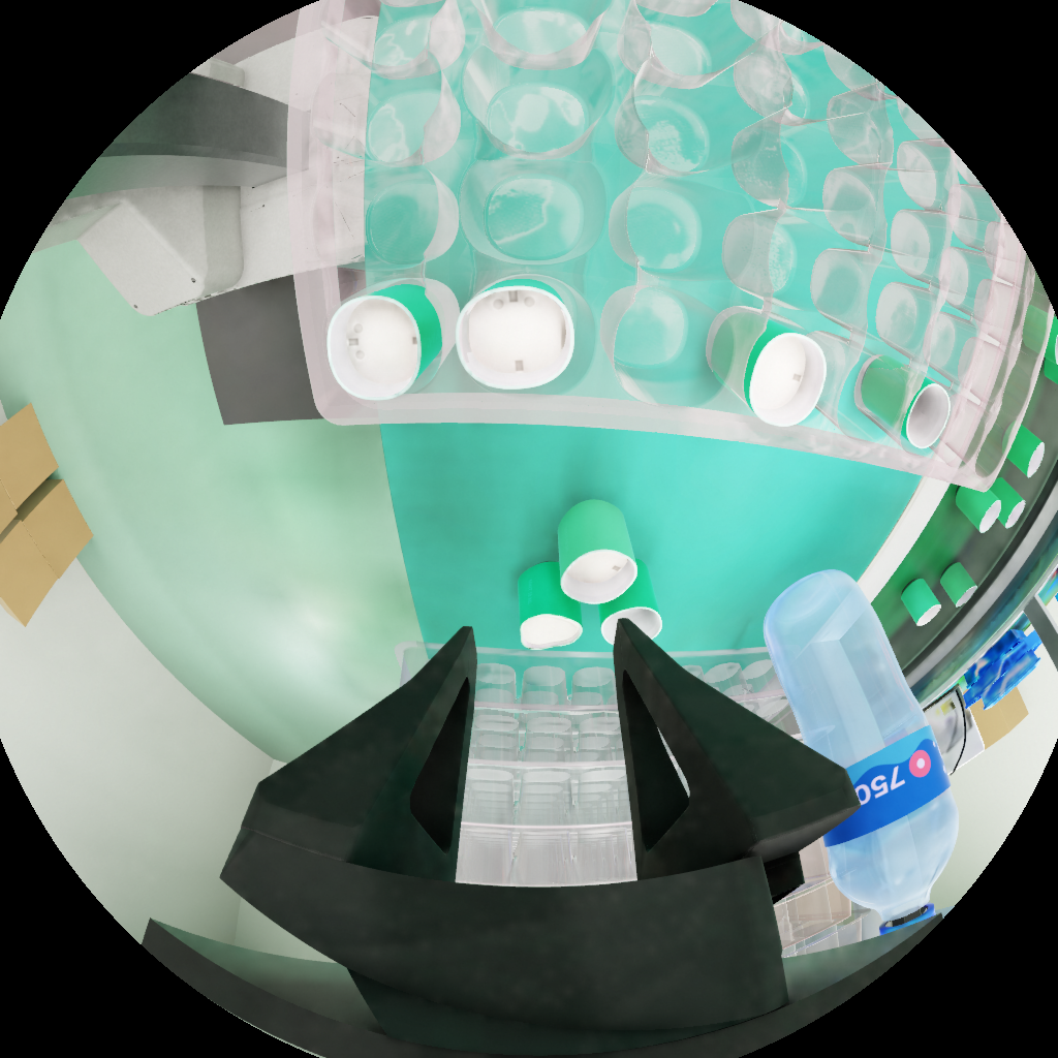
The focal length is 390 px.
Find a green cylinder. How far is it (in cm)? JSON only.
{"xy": [605, 546], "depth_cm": 14.2}
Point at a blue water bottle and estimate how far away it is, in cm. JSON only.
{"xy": [843, 664], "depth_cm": 14.7}
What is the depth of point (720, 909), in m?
0.03
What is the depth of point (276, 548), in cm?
124.0
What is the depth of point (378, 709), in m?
0.06
